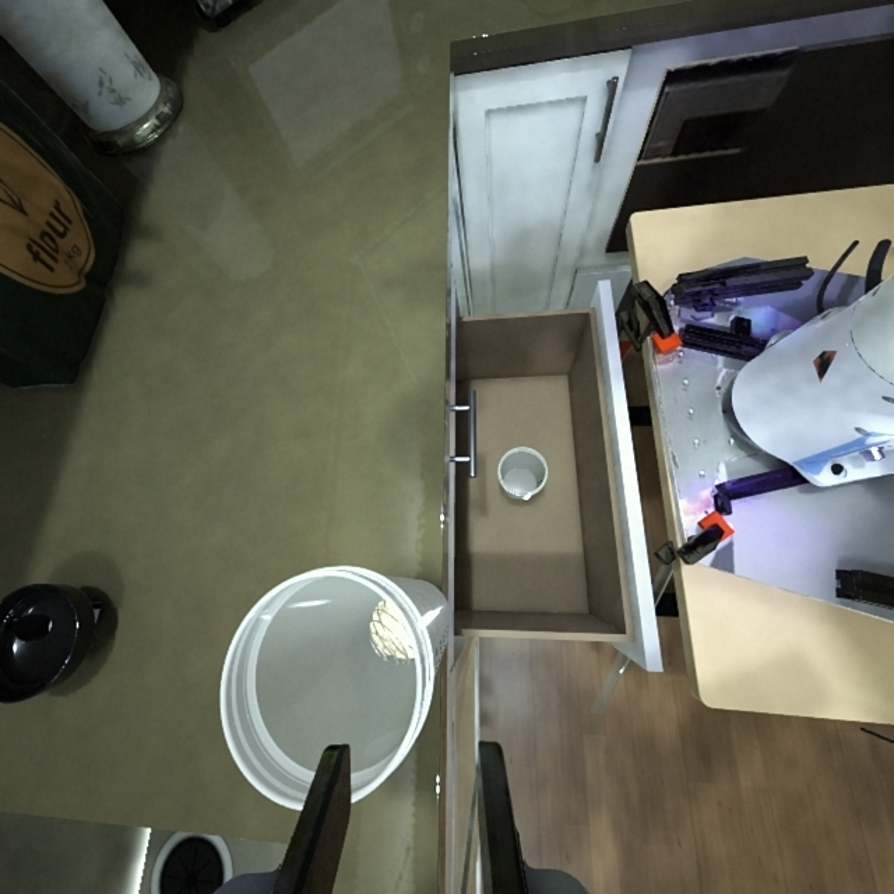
How long would a straight line from the cylinder near 108,144 to the short plastic cup near 524,479 be?
(A) 73.7 inches
(B) 35.6 inches
(C) 17.2 inches
(D) 152.8 inches
(B)
camera to the cylinder near 108,144 distance pls
(A) 23.0 inches
(B) 34.3 inches
(A)
Please work out how wide the short plastic cup near 524,479 is.
(A) 2.5 inches
(B) 6.3 inches
(C) 3.9 inches
(C)
i need the depth for the cabinet door near 555,106
(A) 7.9 inches
(B) 26.2 inches
(C) 47.6 inches
(D) 14.4 inches
(B)
Quick one: depth of the short plastic cup near 524,479?
(A) 32.9 inches
(B) 64.6 inches
(C) 126.8 inches
(D) 16.8 inches
(A)
